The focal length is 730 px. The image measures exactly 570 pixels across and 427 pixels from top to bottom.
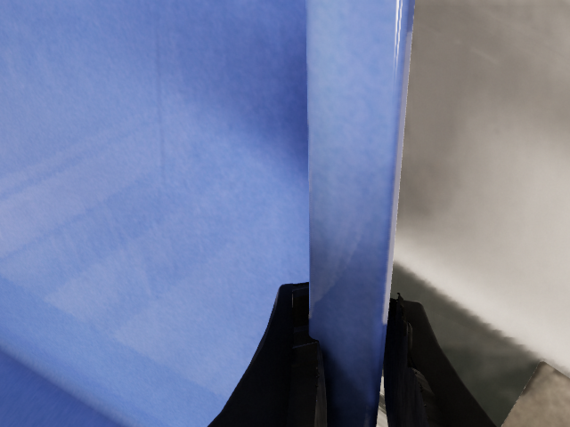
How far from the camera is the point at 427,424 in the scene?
9.8cm

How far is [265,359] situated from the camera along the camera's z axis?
115mm

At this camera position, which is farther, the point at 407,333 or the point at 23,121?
the point at 23,121

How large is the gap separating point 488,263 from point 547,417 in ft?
0.21

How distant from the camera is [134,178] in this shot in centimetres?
17.3

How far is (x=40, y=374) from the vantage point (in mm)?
268

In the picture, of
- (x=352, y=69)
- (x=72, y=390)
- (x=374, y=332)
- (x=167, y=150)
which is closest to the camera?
(x=352, y=69)

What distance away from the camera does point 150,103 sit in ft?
0.51

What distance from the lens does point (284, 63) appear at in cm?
12.8

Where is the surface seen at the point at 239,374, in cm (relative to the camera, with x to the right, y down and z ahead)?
(-1.2, 4.3, 19.2)

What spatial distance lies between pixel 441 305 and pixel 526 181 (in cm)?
8.9

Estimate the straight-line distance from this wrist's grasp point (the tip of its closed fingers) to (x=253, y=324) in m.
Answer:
0.04

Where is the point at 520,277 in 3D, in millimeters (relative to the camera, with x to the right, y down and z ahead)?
(88, 24, 270)

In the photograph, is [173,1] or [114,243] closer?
[173,1]

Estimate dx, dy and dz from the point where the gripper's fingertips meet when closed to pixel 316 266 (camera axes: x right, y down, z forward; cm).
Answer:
(-0.5, -1.1, -3.6)

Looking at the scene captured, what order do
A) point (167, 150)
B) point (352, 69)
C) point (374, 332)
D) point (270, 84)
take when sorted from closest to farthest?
point (352, 69) → point (374, 332) → point (270, 84) → point (167, 150)

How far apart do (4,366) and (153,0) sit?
0.18 meters

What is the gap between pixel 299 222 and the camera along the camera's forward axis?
0.485 ft

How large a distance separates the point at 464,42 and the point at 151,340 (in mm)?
130

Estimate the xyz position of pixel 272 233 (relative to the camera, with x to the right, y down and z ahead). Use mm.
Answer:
(-3, 4, 155)

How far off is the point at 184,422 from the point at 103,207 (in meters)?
0.08

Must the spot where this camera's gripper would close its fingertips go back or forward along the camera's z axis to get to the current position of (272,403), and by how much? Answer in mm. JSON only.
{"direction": "back", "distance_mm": 34}

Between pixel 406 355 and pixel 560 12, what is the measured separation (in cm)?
12.3

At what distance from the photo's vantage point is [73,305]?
0.747ft

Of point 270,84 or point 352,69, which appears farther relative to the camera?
point 270,84

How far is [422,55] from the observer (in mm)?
236

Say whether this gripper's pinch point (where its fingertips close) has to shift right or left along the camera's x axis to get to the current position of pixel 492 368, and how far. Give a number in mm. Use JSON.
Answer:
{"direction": "right", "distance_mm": 81}
